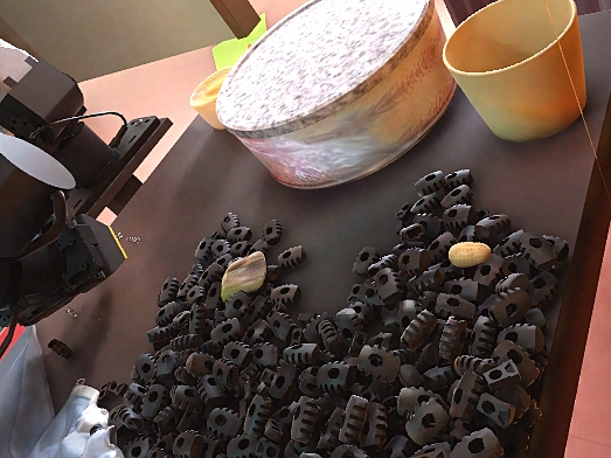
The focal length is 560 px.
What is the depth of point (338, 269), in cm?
38.6
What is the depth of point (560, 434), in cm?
34.2
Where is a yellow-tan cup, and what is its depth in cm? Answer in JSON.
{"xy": [537, 99], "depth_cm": 34.3}
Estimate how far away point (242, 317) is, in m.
0.386
